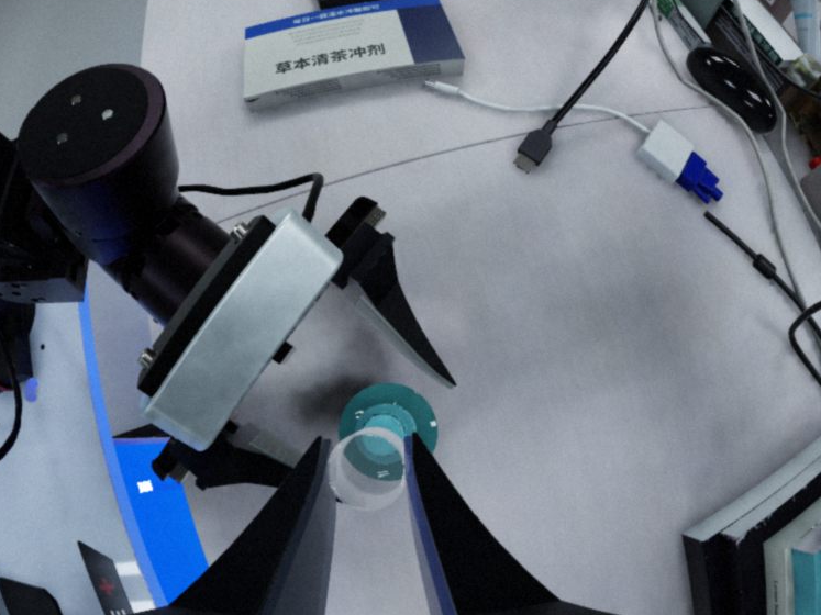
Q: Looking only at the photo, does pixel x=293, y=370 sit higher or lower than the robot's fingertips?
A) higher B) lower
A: A
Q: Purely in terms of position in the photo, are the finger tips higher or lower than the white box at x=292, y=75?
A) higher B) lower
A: B
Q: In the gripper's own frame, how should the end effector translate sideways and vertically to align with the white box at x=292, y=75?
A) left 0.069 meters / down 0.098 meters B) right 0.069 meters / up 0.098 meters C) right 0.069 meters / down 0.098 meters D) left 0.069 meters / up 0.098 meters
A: D
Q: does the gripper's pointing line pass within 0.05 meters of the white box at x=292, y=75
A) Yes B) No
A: B
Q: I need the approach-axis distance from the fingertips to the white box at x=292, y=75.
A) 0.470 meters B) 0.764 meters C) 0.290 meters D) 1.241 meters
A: C
